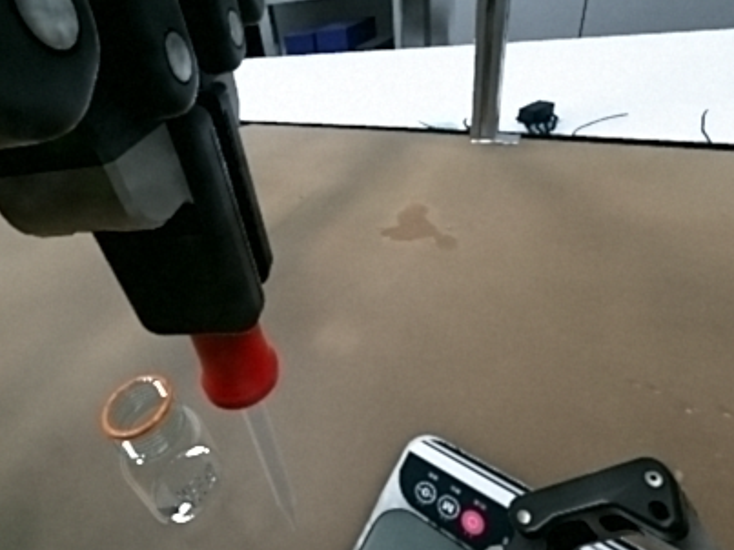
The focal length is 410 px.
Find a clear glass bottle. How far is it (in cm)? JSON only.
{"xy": [157, 430], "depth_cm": 24.1}
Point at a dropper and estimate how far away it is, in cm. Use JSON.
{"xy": [234, 376], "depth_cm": 8.0}
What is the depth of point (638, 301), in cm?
37.4
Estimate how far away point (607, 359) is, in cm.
33.1
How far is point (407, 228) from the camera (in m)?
0.53
